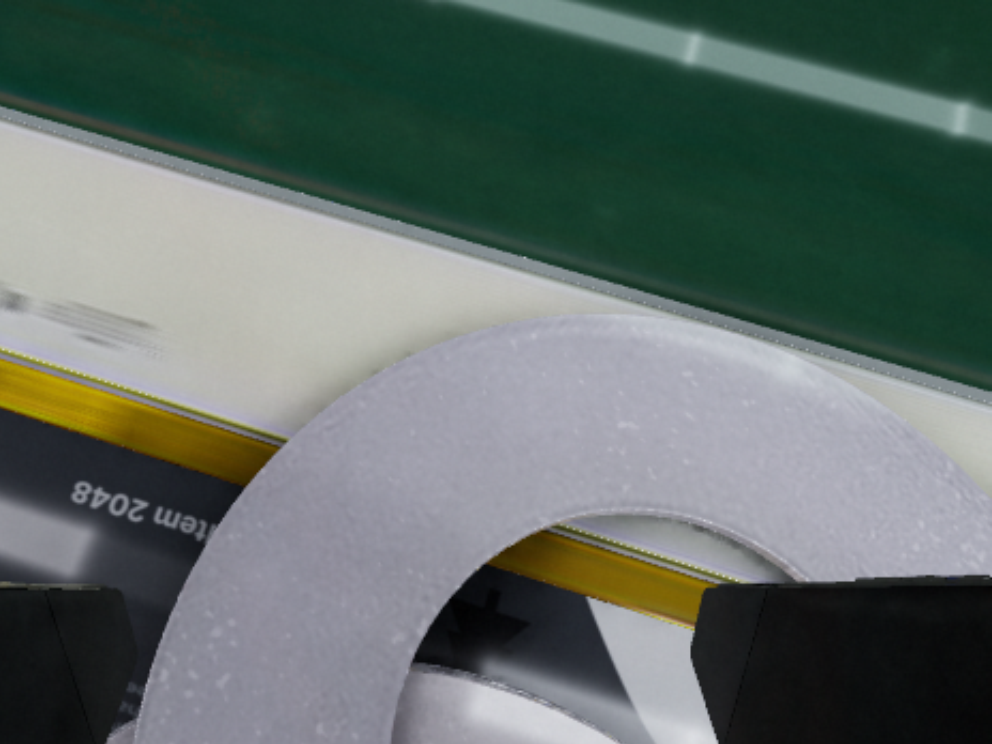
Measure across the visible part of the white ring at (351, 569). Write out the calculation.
Physical size ≈ 17.0 cm
Opposite edges: (145, 690), (872, 396)
Size in pixels = √((872 − 145)² + (690 − 396)²) = 784 px
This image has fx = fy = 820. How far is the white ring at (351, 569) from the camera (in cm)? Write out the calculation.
Depth = focal length × physical size / size in pixels = 820 × 17.0 / 784 = 17.8 cm
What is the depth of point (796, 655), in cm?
7.4
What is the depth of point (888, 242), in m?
0.212
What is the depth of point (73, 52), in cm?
22.8
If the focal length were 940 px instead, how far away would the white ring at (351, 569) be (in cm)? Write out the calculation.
Depth = focal length × physical size / size in pixels = 940 × 17.0 / 784 = 20.4 cm
